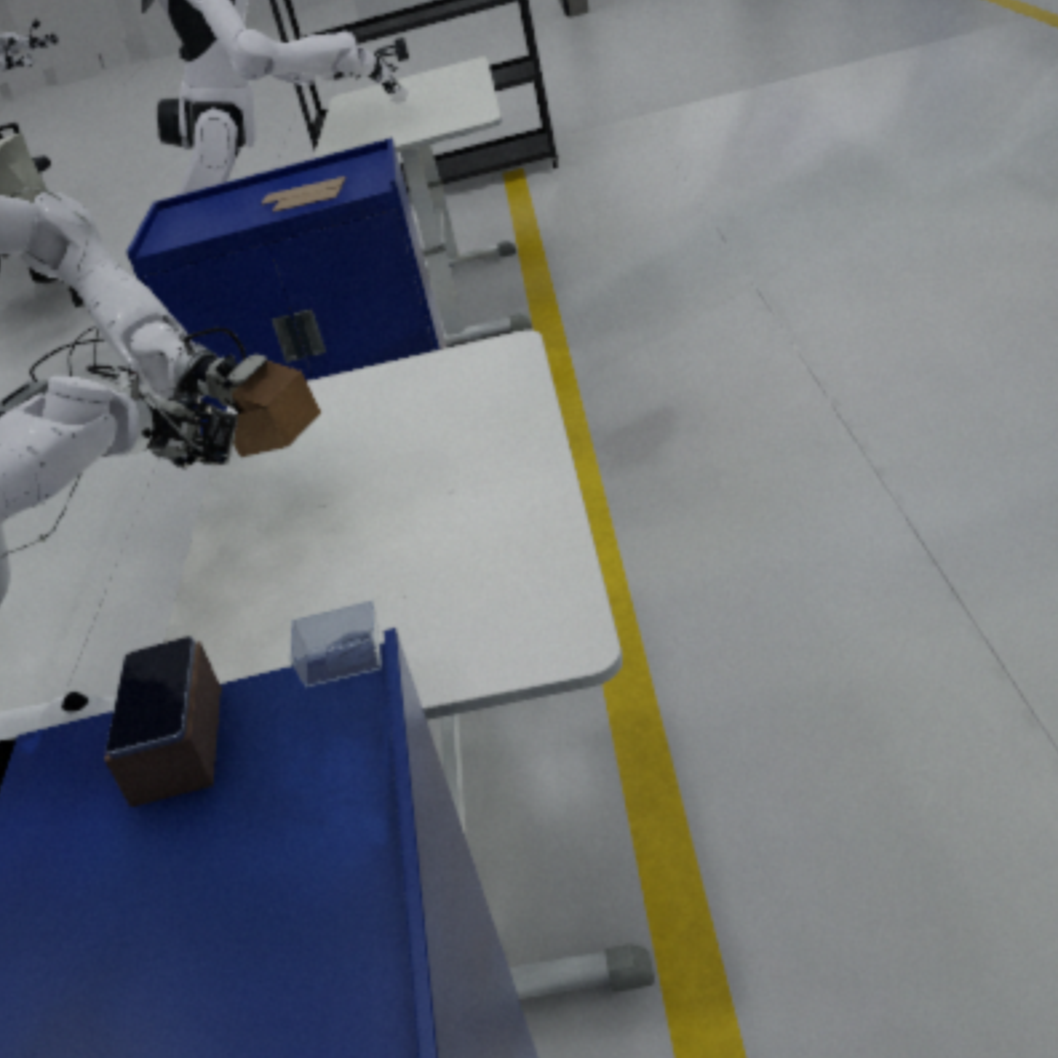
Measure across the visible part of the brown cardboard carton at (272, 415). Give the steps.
True size ≈ 11.0 cm
Endpoints: (241, 384), (296, 439)
Size in pixels = sqrt((296 - 241)^2 + (439 - 384)^2) = 78 px
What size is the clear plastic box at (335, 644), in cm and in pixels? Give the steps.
True size ≈ 9.3 cm
Endpoints: (291, 655), (378, 634)
Size in pixels = sqrt((378 - 291)^2 + (655 - 634)^2) = 89 px
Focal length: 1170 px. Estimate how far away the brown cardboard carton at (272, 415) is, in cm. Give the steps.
Distance from the camera = focal length * true size / size in pixels = 1170 * 11.0 / 78 = 165.0 cm
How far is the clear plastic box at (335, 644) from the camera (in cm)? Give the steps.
Distance from the camera = focal length * true size / size in pixels = 1170 * 9.3 / 89 = 122.3 cm
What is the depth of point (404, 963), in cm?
87.9
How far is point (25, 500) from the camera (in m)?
1.367
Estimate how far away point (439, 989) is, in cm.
87.6
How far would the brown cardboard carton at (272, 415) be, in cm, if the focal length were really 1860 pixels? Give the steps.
Distance from the camera = focal length * true size / size in pixels = 1860 * 11.0 / 78 = 262.3 cm
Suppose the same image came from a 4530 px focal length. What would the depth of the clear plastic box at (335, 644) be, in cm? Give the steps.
Distance from the camera = focal length * true size / size in pixels = 4530 * 9.3 / 89 = 473.4 cm
